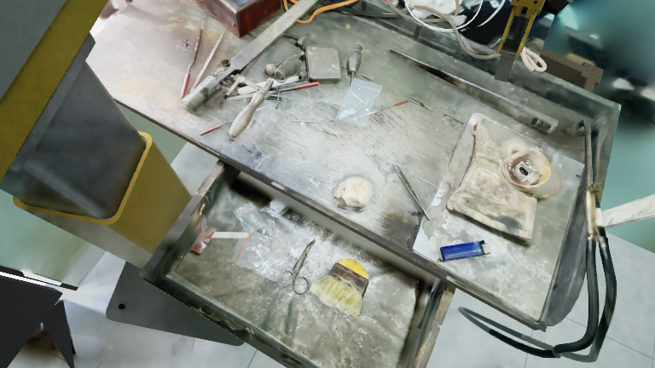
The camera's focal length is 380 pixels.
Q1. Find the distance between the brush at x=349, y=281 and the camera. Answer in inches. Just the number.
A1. 26.7

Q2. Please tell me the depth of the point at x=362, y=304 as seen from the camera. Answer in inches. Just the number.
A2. 26.4

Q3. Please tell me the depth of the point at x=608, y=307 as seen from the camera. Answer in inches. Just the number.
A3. 23.1

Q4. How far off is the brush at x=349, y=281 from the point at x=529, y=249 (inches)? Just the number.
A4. 12.2

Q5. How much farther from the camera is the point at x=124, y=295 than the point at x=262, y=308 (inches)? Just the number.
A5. 20.3

